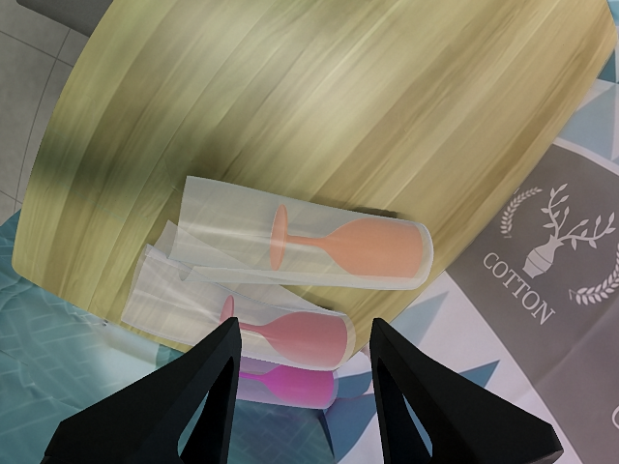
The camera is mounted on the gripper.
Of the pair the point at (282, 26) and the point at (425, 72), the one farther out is the point at (425, 72).
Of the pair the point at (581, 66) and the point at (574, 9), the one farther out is the point at (581, 66).
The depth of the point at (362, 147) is 14 inches.
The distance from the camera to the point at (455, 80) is 13 inches.
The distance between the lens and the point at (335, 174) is 15 inches.
